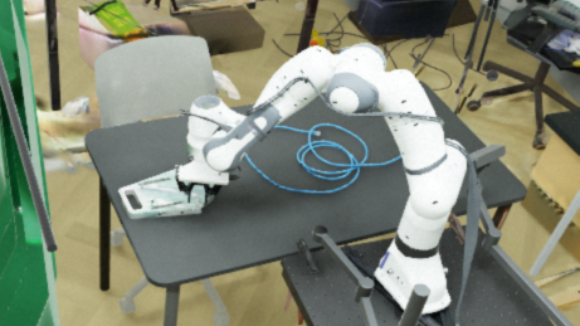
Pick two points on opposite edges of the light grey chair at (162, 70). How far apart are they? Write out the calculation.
Actual size ~ 29.4 cm
Edges: (156, 36), (171, 115)
Size in pixels = sqrt((171 - 156)**2 + (115 - 36)**2) = 80 px
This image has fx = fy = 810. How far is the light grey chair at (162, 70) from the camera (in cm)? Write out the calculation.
Distance from the camera = focal length * actual size / size in pixels = 810 * 29.4 / 80 = 297.7 cm
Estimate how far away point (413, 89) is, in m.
1.846
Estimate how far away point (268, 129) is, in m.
1.979
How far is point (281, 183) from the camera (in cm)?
252.5
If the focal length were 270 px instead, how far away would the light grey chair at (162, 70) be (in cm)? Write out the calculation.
Distance from the camera = focal length * actual size / size in pixels = 270 * 29.4 / 80 = 99.2 cm
